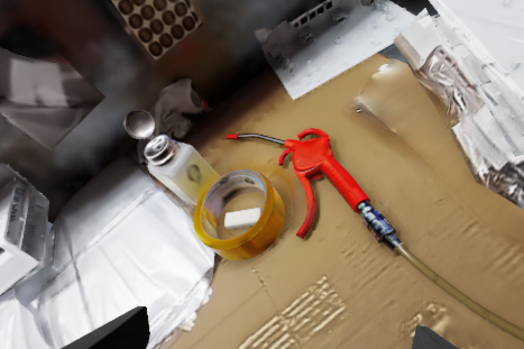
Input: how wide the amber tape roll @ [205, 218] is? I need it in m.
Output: Just about 0.100 metres.
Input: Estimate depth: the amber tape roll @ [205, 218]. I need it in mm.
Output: Close to 374 millimetres.
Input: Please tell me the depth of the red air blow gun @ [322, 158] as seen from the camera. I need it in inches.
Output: It's roughly 14.0 inches from the lens.
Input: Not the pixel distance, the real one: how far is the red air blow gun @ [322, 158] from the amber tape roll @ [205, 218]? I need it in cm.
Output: roughly 16.1 centimetres
